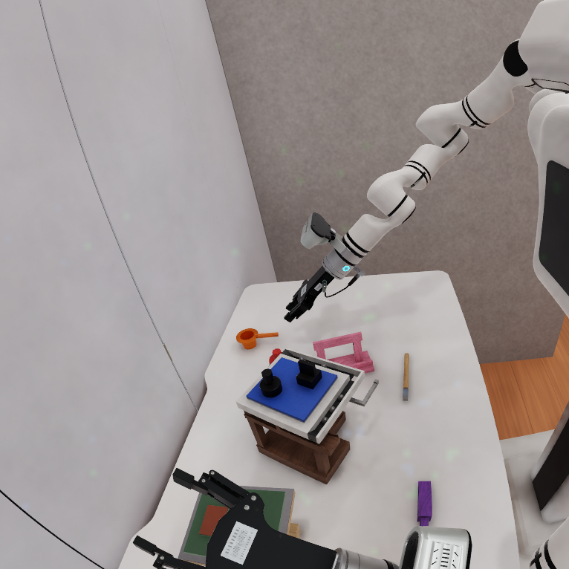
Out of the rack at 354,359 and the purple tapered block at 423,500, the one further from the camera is the rack.
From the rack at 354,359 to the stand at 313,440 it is 31.3 centimeters.
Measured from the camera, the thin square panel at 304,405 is 49.9 centimeters away.
